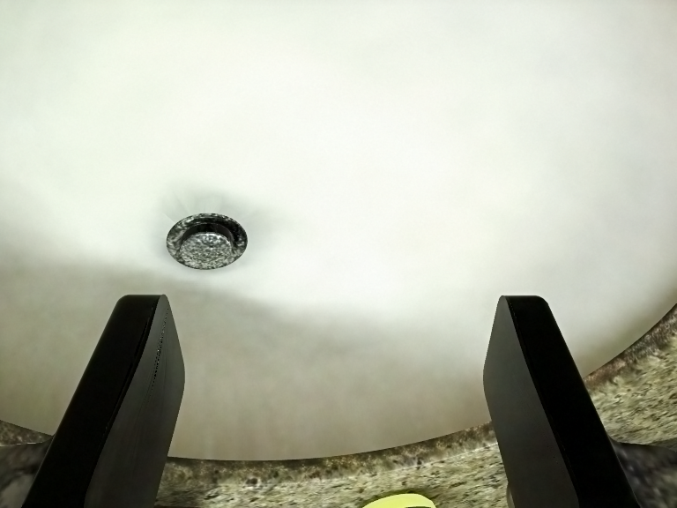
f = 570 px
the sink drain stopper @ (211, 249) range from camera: 41.6 cm
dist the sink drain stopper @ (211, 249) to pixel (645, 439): 36.3 cm
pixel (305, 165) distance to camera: 38.3 cm
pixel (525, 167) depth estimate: 36.6 cm
